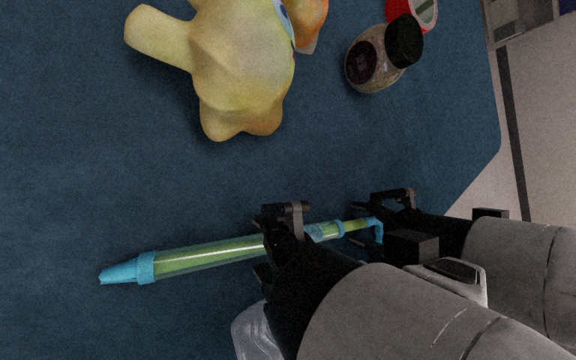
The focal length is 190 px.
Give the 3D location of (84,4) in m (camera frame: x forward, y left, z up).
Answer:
(0.185, 0.201, 0.173)

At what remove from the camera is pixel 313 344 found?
7.5 cm

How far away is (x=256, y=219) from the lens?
0.773 feet

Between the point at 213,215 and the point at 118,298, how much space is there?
0.12 meters

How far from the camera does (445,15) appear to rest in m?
0.49

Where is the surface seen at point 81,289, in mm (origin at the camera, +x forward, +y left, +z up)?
(188, 207, -109)

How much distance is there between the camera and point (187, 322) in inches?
9.08

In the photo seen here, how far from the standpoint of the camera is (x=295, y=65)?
29.3cm

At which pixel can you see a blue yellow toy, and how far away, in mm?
(194,260), 206 mm

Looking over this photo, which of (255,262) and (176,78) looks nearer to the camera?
(176,78)

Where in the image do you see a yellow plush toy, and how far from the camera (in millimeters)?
(236,36), 154 millimeters

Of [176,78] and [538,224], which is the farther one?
[176,78]

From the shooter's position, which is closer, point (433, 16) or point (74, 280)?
point (74, 280)

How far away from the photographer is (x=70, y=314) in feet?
0.60

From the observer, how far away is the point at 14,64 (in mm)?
166

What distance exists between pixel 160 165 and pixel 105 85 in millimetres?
93

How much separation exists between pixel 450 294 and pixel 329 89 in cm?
32.0

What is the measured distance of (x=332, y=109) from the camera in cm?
32.7

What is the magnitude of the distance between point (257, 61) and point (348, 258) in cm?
17.4
